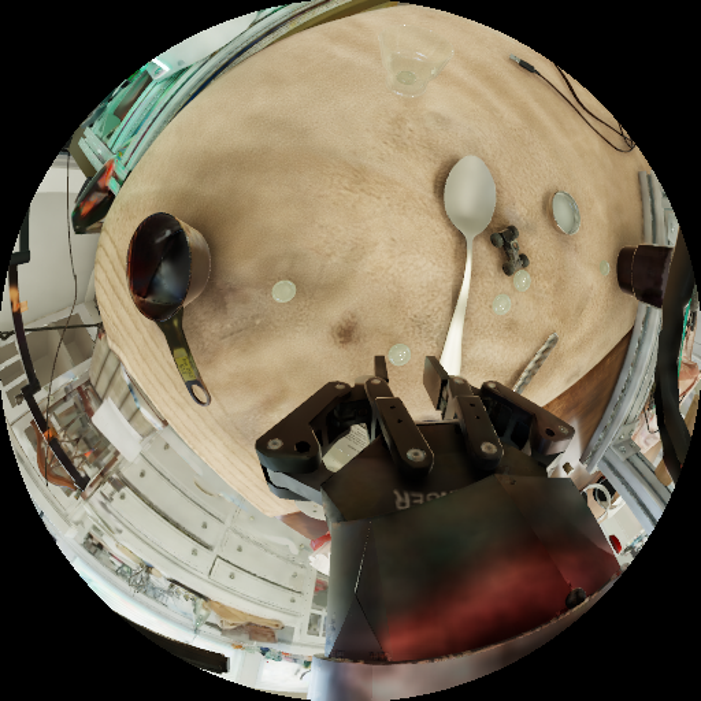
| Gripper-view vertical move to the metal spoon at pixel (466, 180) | Up. |
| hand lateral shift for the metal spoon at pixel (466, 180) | Right 4.9 cm. |
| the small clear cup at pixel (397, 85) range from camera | 10.5 cm. |
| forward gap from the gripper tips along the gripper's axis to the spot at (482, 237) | 3.2 cm. |
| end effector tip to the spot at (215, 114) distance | 28.9 cm. |
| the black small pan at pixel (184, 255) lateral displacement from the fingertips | Left 18.9 cm. |
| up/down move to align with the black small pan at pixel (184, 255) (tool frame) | Up 9.1 cm. |
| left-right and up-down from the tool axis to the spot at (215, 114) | Left 16.5 cm, up 23.5 cm. |
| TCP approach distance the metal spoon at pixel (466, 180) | 2.4 cm. |
